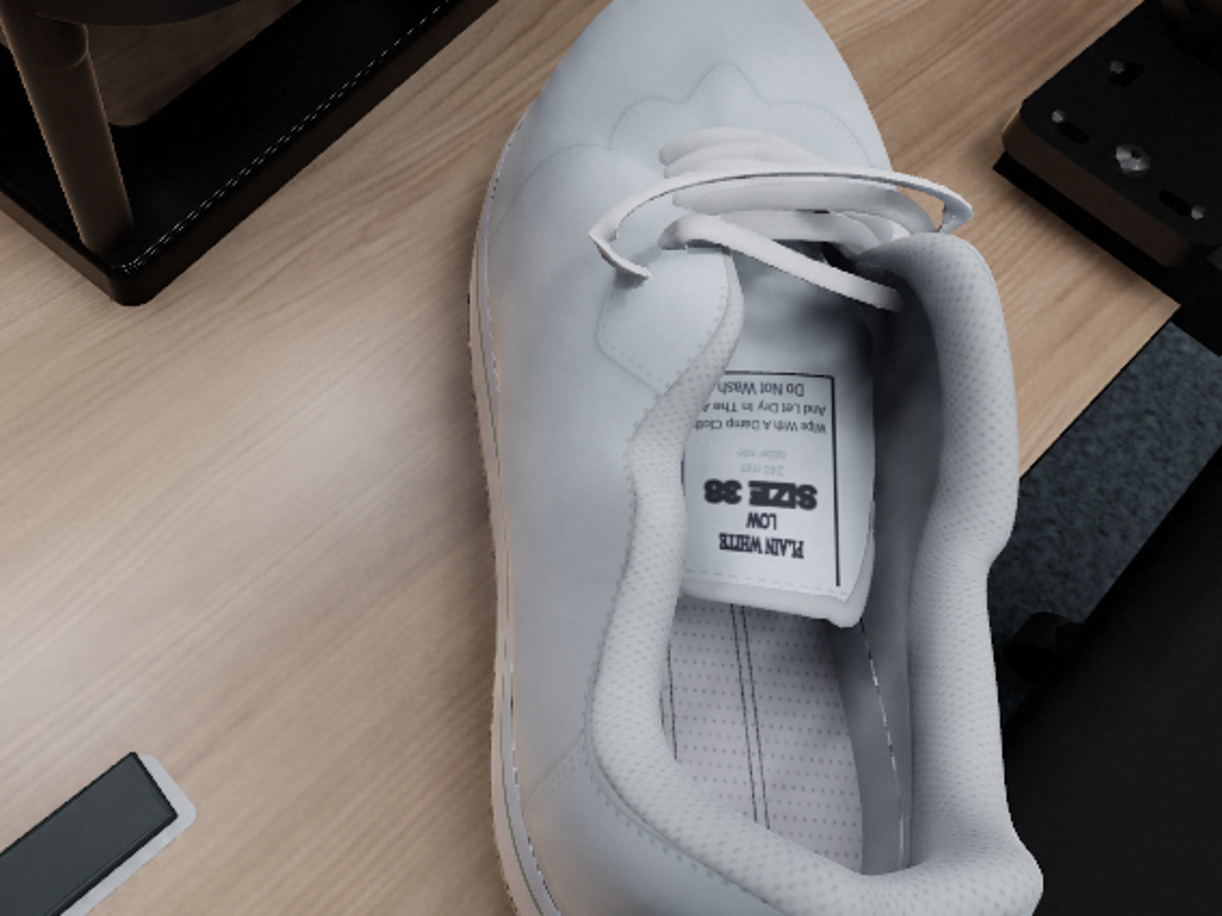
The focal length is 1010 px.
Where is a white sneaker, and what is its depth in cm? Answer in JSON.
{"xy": [682, 380], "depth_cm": 16.3}
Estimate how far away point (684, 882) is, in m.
0.136
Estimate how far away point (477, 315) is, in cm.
25.8
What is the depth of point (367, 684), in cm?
24.2
